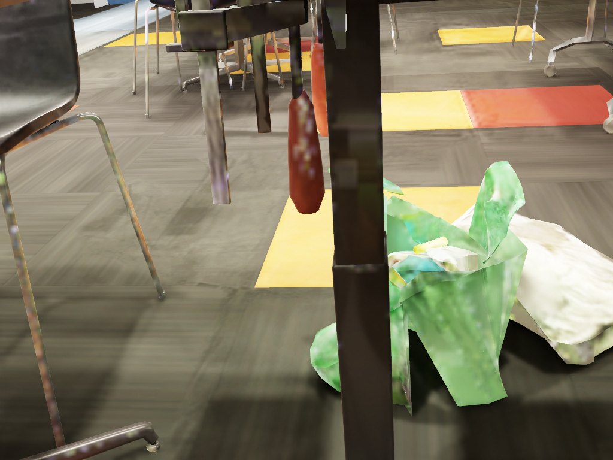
1. How far is pixel column 0, row 141 from me, looking through this camera? Use m. Just the number.
1.01
2. How far is the chair seen at column 38, row 34 from me, looking through this camera? Use m. Just the number.
1.25
3. How far is the green carrier bag seen at column 460, row 309 from me, looking through this camera? Use m. Just the number.
1.05
4. How far is pixel column 548, row 372 from me, looking through this camera? Use m. Just the number.
1.20
5. How far is pixel column 155, row 209 from me, looking through this camera? Use m. Just the number.
2.03
6. How far is pixel column 394, row 138 from me, looking through this camera? Use m. Just the number.
2.51
7. Is the separation between pixel column 473, row 383 and the camera under 0.8 metres? Answer yes or no.
No.
